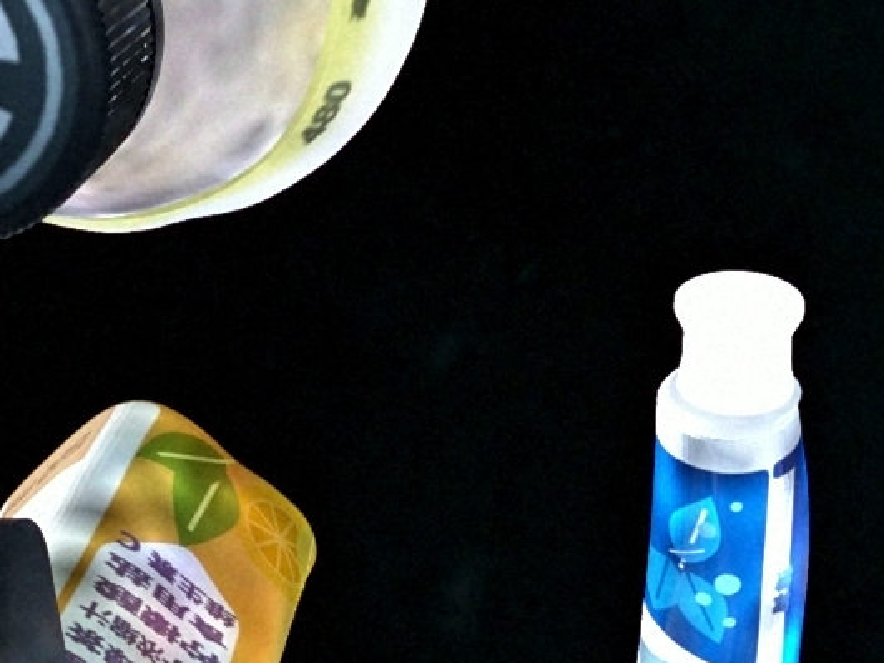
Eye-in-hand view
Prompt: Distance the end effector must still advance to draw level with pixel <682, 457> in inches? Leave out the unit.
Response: 7.0

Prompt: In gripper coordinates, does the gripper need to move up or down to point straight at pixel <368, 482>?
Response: down

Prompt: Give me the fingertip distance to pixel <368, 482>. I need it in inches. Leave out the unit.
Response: 9.3

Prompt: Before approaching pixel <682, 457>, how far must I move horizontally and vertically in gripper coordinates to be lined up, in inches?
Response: 0.4 to the right, then 2.9 down

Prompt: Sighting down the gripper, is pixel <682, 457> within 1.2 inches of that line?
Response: no

